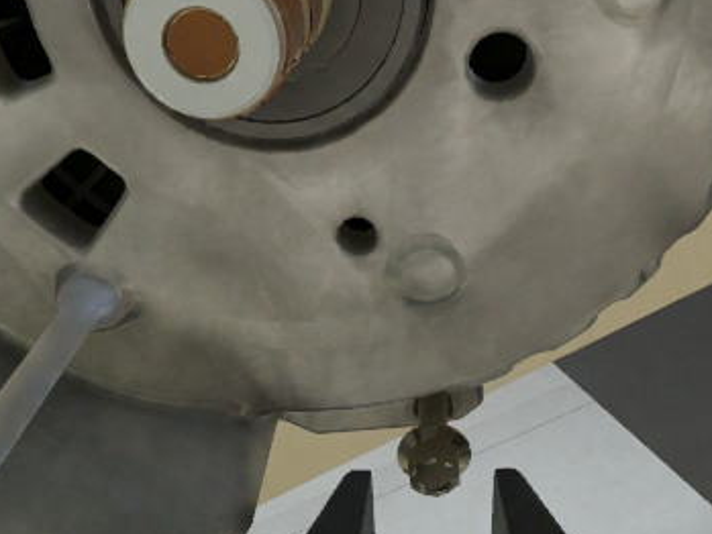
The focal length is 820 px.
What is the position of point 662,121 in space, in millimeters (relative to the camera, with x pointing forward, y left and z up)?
(89, -34, 16)

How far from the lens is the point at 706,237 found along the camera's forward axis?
231 mm

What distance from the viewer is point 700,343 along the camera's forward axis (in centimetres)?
82.9

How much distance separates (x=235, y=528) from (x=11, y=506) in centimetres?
2.8

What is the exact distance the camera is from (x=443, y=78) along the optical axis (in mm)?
87

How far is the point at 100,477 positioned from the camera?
0.108m

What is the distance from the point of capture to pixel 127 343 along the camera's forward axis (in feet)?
0.355

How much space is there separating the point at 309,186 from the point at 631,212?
38 millimetres

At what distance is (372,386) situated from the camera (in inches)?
4.28

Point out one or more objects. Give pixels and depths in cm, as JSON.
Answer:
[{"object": "long dark bolt", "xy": [449, 451], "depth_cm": 11.2}]

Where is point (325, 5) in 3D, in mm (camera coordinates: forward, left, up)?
(79, 3, 25)

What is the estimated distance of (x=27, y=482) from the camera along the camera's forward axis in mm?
108

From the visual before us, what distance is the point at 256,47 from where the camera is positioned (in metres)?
0.061

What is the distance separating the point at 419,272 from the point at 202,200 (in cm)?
2.6
